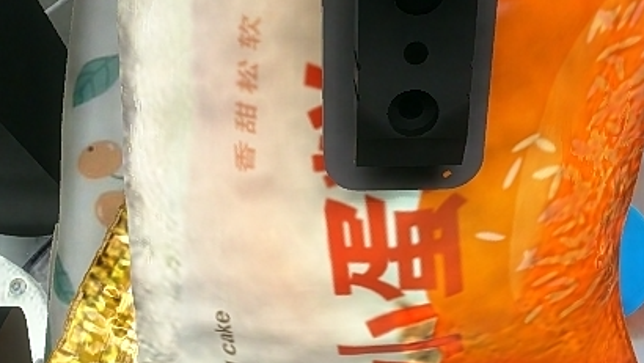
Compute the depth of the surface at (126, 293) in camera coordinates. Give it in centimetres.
about 37.7cm
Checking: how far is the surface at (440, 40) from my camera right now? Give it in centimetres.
about 10.1cm
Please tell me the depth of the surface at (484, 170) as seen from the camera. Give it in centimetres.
about 12.0cm
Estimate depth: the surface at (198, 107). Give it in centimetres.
about 12.7cm
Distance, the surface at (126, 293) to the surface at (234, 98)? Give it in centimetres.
about 27.1cm
